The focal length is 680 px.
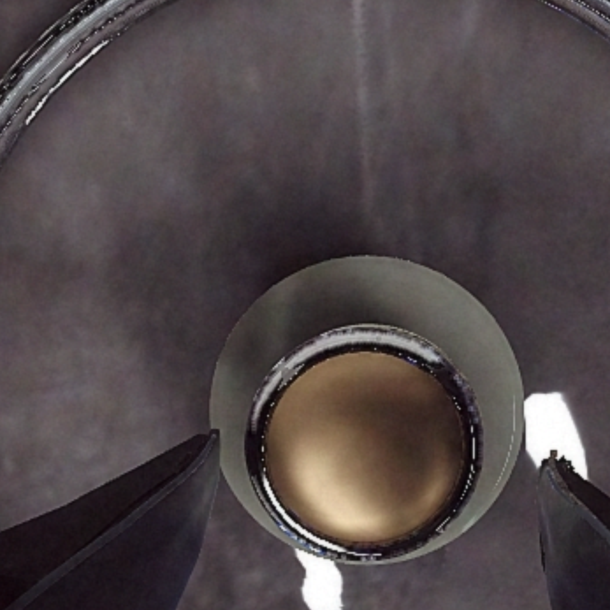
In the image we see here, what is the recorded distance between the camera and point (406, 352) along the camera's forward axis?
0.122 meters

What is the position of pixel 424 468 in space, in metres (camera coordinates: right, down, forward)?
(0.022, 0.030, 0.121)

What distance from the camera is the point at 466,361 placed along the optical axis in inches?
5.82

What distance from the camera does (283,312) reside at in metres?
0.152

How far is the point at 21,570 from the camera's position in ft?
0.257

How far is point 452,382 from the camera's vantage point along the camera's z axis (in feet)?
0.398

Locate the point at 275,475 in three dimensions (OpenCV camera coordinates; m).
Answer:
(-0.005, 0.032, 0.125)

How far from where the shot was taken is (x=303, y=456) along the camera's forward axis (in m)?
0.123

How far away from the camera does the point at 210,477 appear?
0.121 meters

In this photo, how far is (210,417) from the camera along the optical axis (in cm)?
15.6

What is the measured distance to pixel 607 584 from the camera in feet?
0.288

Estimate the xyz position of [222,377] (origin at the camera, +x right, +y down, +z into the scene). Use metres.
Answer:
(-0.018, 0.017, 0.154)
